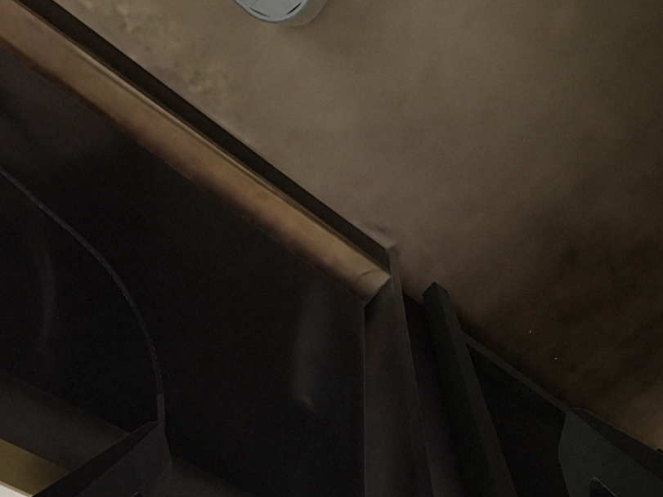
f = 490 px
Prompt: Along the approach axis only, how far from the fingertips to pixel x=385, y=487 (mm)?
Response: The gripper's remaining advance to be level with pixel x=385, y=487 is 269 mm.

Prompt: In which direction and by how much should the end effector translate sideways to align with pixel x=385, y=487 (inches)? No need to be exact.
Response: To be in line with pixel x=385, y=487, the fingertips should slide 1 in right.

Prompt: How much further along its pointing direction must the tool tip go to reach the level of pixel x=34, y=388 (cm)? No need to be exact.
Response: The gripper's remaining advance to be level with pixel x=34, y=388 is 12 cm.

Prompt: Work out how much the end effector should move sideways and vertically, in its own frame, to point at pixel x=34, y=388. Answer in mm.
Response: The sideways and vertical offset from the gripper's axis to pixel x=34, y=388 is 170 mm left and 84 mm down.

